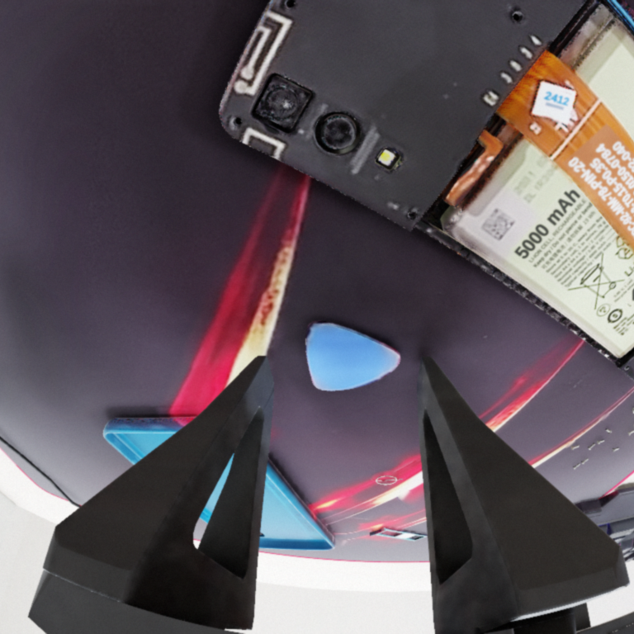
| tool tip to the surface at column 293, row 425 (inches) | 1.9 |
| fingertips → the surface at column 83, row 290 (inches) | 3.6 |
